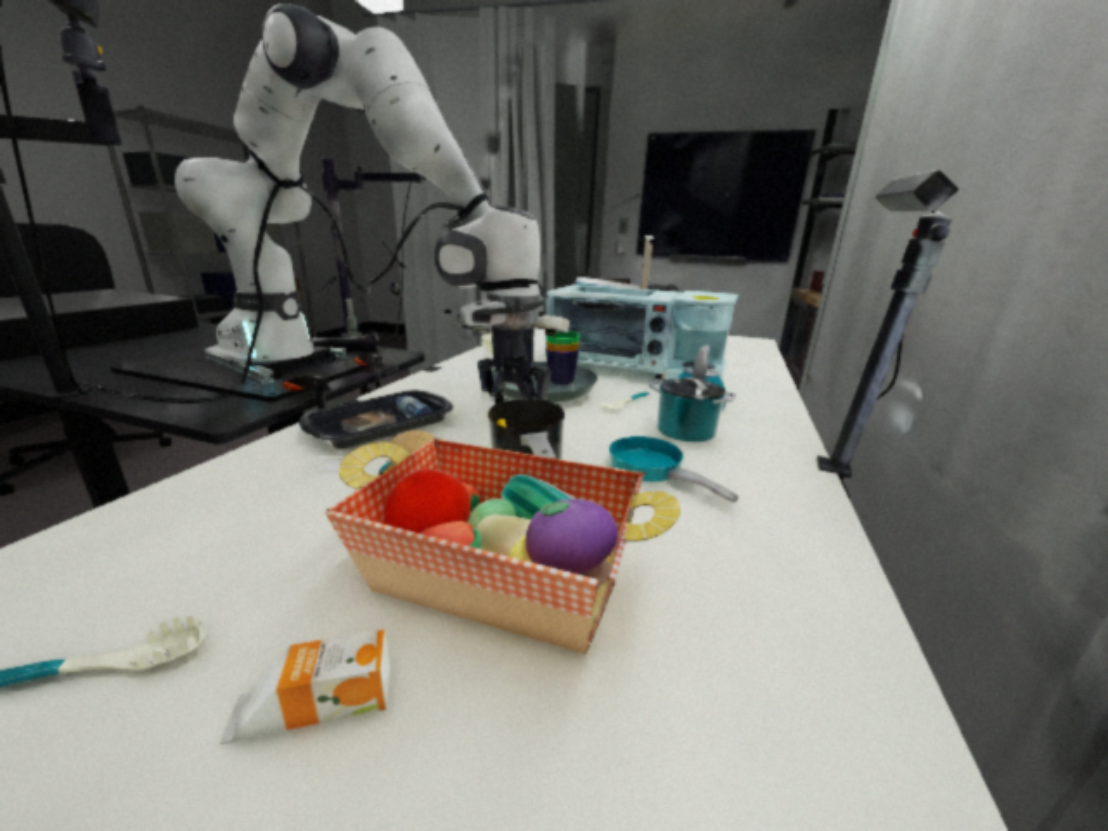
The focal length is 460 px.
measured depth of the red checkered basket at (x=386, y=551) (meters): 0.40
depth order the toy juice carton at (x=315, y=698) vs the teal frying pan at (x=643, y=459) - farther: teal frying pan
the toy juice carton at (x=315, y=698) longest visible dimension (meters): 0.12
